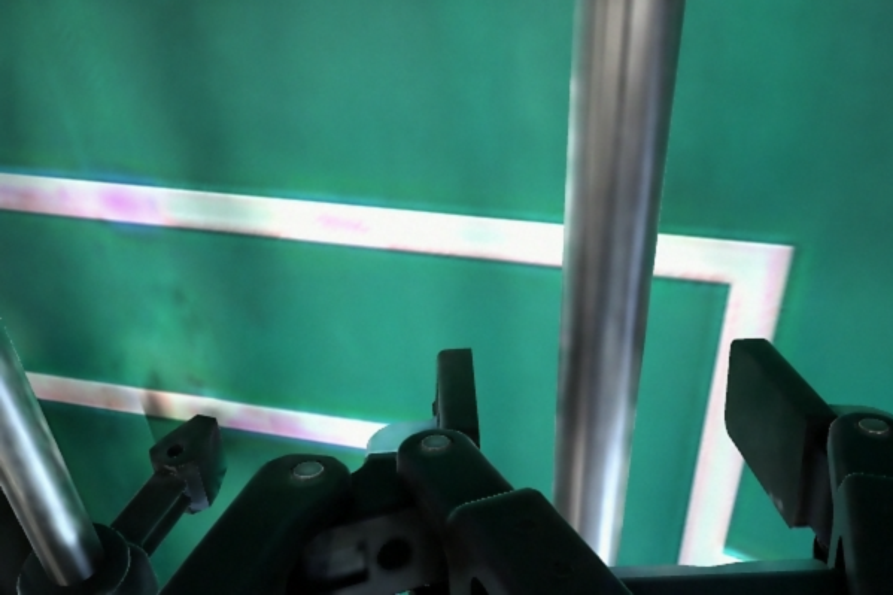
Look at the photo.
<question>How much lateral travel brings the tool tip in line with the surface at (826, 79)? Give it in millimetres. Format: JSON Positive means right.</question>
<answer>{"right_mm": 57}</answer>
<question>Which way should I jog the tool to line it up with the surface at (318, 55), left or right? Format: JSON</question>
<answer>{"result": "left"}</answer>
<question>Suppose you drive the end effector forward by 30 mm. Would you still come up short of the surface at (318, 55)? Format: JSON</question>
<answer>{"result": true}</answer>
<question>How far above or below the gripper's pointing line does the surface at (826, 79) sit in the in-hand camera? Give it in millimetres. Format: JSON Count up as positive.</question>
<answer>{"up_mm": 59}</answer>
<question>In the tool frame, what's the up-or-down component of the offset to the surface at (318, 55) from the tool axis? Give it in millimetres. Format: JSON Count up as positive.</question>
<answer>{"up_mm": 63}</answer>
